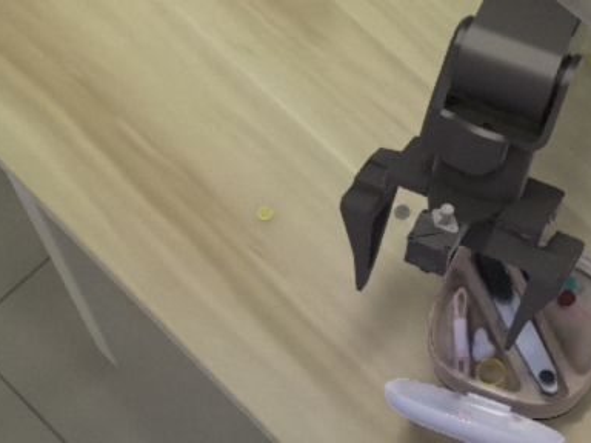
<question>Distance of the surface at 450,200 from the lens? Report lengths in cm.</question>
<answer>~103 centimeters</answer>
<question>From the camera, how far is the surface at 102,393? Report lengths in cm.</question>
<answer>~200 centimeters</answer>
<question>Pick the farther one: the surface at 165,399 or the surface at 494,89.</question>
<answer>the surface at 165,399</answer>
